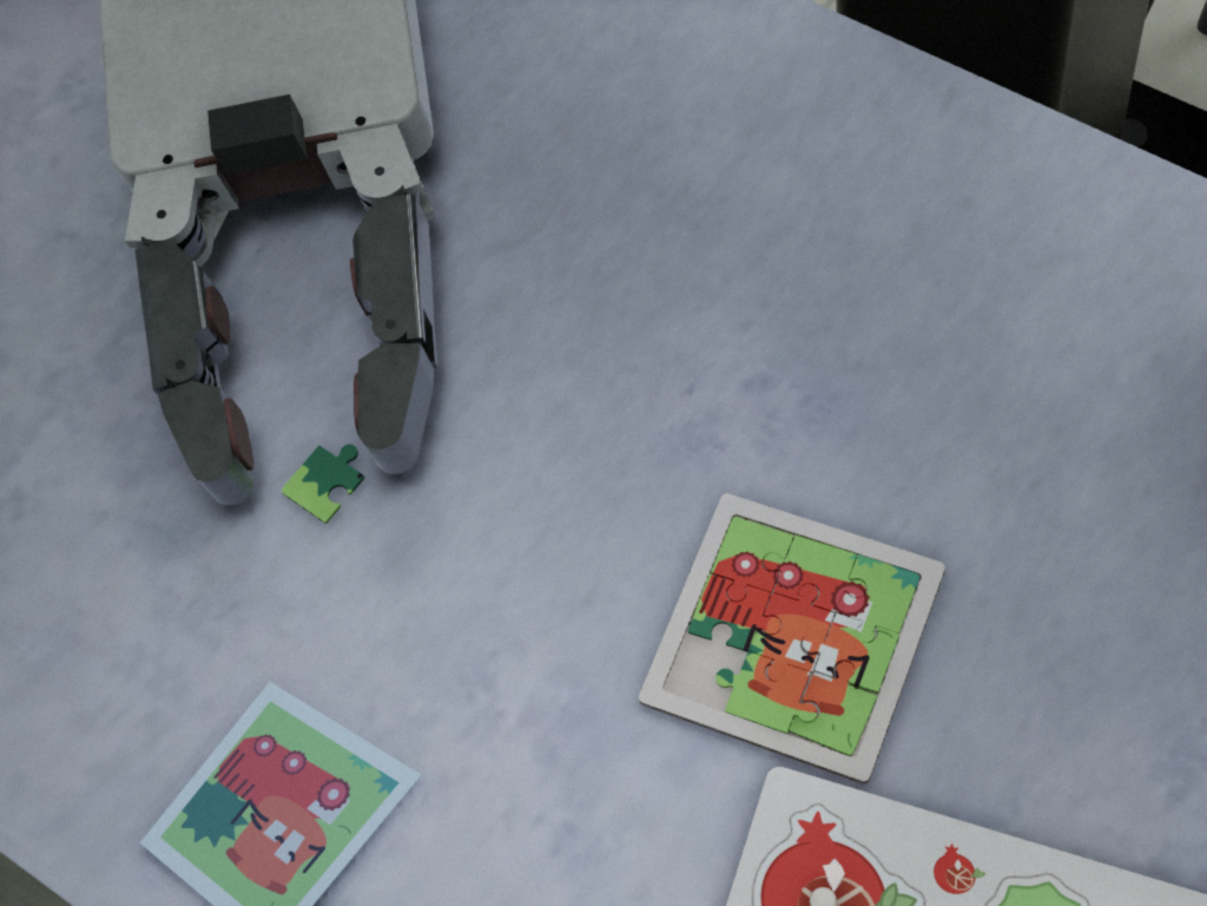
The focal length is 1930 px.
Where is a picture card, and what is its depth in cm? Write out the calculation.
Pixel: (242, 845)
Opposite edges: (207, 900), (345, 728)
Size in pixels = √((345 - 207)² + (900 - 728)²) = 221 px
True size ≈ 9.5 cm
Depth = focal length · true size / size in pixels = 1930 · 9.5 / 221 = 83.0 cm
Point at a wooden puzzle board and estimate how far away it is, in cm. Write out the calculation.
Pixel: (670, 683)
Opposite edges: (681, 594), (907, 675)
Size in pixels = √((907 - 681)² + (675 - 594)²) = 240 px
True size ≈ 10.7 cm
Depth = focal length · true size / size in pixels = 1930 · 10.7 / 240 = 86.0 cm
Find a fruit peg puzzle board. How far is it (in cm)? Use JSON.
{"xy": [945, 864], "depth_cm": 80.5}
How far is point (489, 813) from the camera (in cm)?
84.6
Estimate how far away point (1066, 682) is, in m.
0.840
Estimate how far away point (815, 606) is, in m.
0.863
